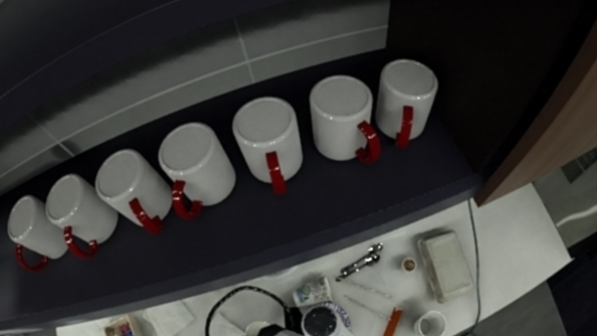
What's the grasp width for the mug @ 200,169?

7.9 cm

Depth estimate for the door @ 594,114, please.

27.3 cm

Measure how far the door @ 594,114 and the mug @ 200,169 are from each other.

53.6 cm

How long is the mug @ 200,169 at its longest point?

11.9 cm

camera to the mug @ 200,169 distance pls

37.4 cm

